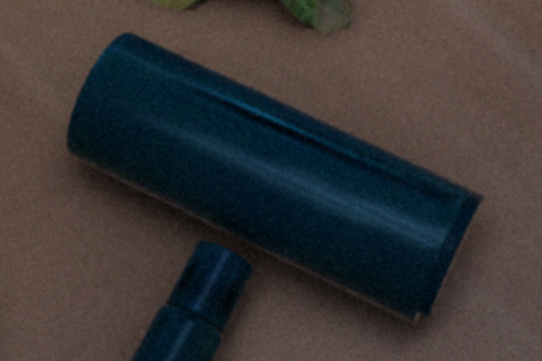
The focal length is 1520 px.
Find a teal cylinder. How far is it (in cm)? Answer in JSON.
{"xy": [162, 103], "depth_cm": 65.4}
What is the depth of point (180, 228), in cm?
69.1
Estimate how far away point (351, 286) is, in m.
0.64
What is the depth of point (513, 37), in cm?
74.3
